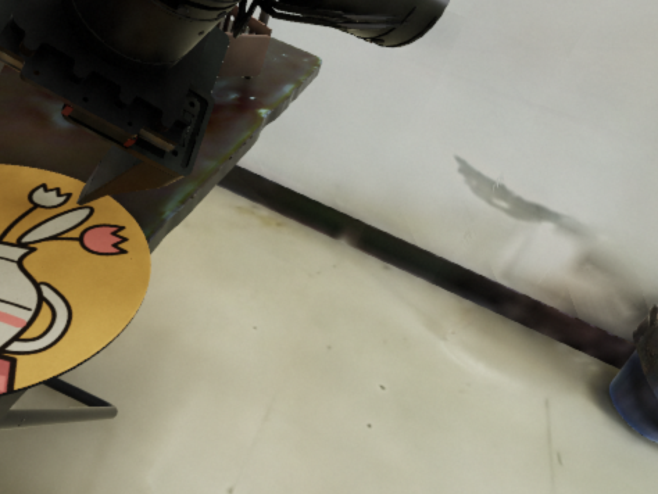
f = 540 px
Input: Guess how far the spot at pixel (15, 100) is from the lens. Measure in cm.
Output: 37.8 cm
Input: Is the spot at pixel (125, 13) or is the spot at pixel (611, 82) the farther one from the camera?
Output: the spot at pixel (611, 82)
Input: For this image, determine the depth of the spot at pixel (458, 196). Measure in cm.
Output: 138.6 cm
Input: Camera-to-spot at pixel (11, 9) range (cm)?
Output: 21.9 cm
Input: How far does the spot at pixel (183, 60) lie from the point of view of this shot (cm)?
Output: 24.6 cm
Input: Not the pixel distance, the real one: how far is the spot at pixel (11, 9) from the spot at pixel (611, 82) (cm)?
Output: 120.7 cm
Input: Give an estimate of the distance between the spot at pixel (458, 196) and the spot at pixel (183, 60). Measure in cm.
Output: 120.9 cm
